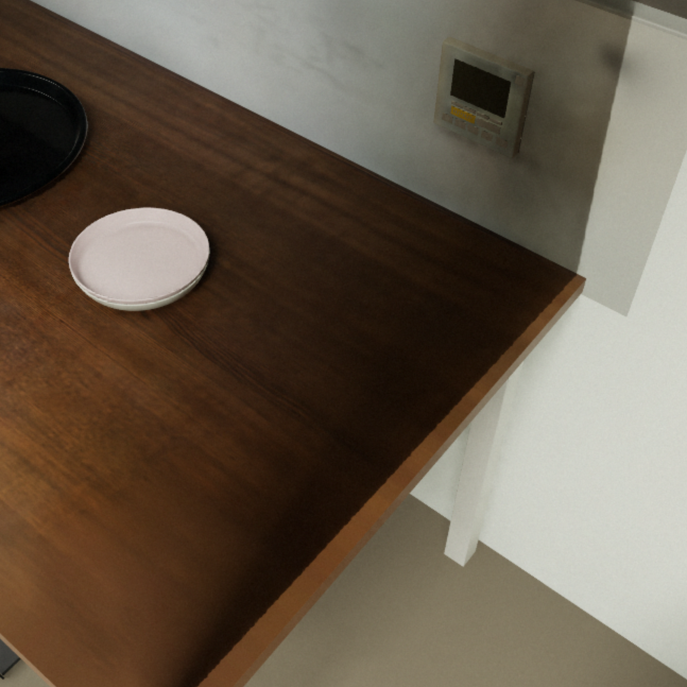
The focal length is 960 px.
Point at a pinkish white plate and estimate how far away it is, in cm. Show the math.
Pixel: (147, 251)
Opposite edges: (69, 256), (207, 256)
Span in pixels = 207 − 69 = 138 px
True span ≈ 18.2 cm
Depth = focal length × true span ÷ span in pixels = 960 × 18.2 ÷ 138 = 126.6 cm
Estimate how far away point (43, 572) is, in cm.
98.2
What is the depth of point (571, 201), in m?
1.199
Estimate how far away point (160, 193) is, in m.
1.384
